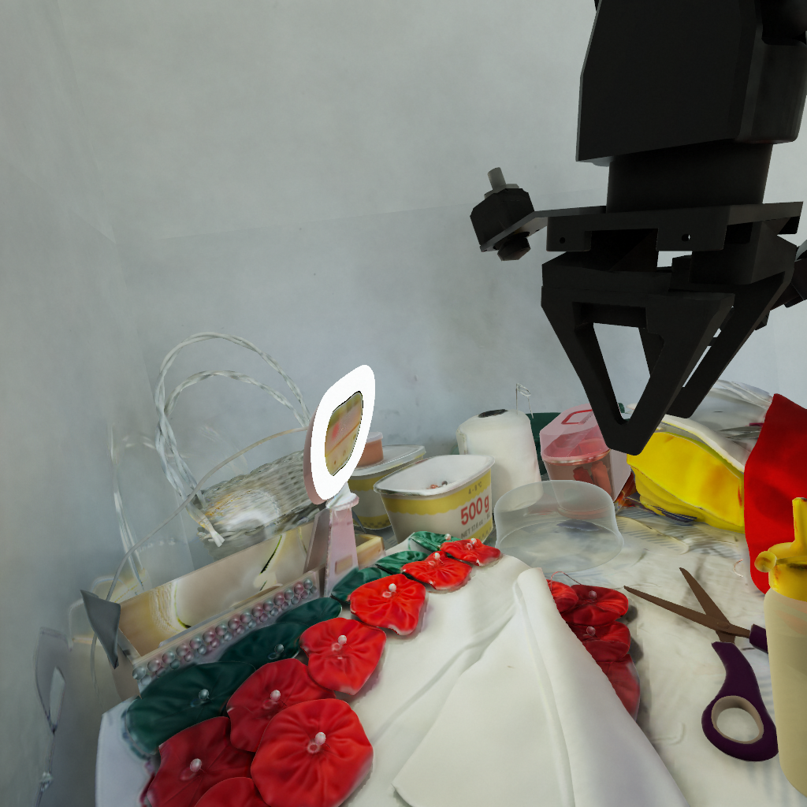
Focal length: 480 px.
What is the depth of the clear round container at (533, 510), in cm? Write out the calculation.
Physical span ≈ 12.2 cm
Opposite edges: (496, 528), (616, 525)
Span in the image = √((616 - 496)² + (528 - 525)²) = 120 px
Depth = focal length · physical span / span in the image = 480 · 12.2 / 120 = 48.8 cm
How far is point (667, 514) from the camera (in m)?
0.554
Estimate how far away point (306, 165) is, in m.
0.870
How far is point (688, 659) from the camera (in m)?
0.334
